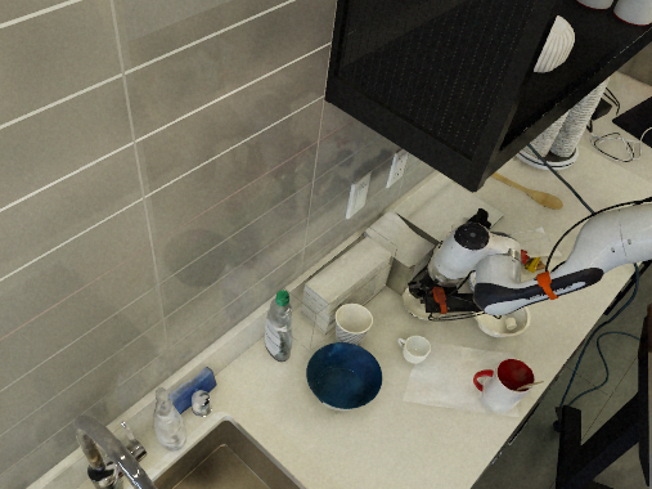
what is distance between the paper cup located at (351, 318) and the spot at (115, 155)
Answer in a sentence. I'd say 0.81 meters.
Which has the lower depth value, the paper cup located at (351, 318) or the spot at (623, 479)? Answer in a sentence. It's the paper cup located at (351, 318).
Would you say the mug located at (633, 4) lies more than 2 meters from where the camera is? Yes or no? No.
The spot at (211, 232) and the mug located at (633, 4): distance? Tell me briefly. Roughly 1.02 meters in a straight line.
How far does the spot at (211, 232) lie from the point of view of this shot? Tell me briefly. About 1.08 meters from the camera.
